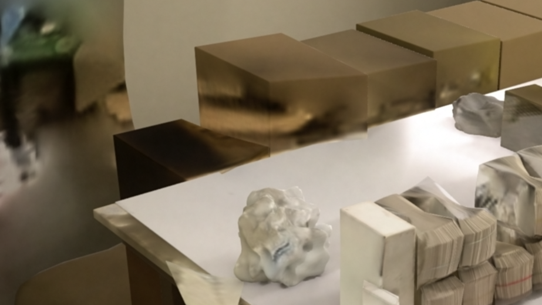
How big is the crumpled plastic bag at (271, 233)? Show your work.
Real size ~ 17.9 cm
Endpoints: (239, 231), (328, 239)
Size in the image = sqrt((328 - 239)**2 + (239 - 231)**2) = 89 px
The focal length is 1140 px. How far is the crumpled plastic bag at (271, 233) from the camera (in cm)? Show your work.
Distance = focal length * real size / size in the image = 1140 * 17.9 / 89 = 229.3 cm
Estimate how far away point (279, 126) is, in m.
2.840
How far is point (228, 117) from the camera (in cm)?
298.9
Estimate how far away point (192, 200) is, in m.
2.603
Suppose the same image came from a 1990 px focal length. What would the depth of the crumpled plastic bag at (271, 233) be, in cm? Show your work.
Distance = focal length * real size / size in the image = 1990 * 17.9 / 89 = 400.2 cm
